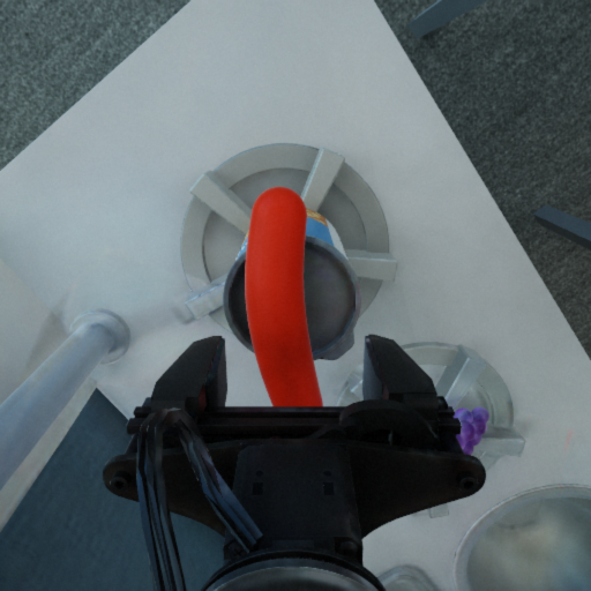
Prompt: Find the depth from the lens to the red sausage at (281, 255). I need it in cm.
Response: 19.2

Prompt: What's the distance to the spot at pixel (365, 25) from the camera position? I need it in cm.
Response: 27.5

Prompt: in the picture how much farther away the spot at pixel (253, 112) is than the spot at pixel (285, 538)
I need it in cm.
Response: 19.2

